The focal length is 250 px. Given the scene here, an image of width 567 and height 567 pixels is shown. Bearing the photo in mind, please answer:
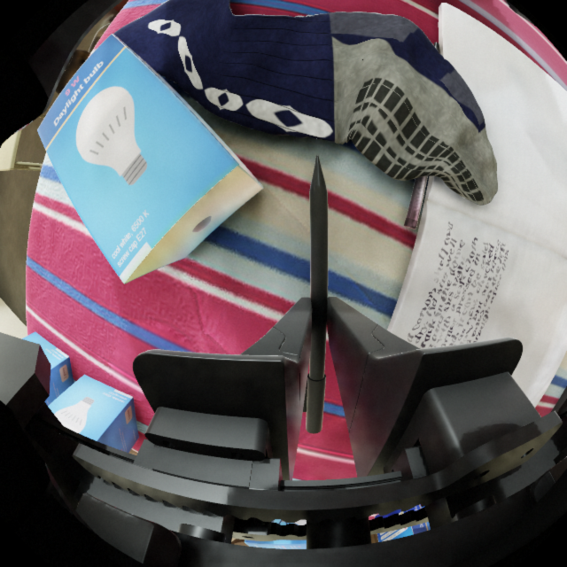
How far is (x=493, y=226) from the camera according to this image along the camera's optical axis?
12.9cm

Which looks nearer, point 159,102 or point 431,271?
point 159,102

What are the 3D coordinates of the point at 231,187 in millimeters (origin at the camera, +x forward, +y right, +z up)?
(95, -21, 39)

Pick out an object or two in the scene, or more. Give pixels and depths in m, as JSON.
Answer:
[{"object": "dark grey pen", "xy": [314, 389], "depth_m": 0.114}, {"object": "blue bulb box", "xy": [151, 192], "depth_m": 0.079}]

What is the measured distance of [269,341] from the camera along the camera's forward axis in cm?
6.8

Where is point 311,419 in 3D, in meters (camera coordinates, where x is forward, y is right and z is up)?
(0.120, 0.015, -0.072)

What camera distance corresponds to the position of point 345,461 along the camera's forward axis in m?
0.193

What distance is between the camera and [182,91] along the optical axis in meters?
0.124

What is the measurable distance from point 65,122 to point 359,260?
18.0cm

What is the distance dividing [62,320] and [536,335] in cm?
44.2

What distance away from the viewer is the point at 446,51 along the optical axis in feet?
0.312

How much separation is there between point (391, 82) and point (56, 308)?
0.321 m

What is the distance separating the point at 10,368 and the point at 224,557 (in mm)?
52

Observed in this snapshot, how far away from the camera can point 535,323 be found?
139 mm

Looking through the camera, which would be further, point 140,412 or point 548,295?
point 140,412

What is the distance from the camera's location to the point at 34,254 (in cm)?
16.2

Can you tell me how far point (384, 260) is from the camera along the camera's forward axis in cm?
14.5

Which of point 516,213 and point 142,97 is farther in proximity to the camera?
point 516,213
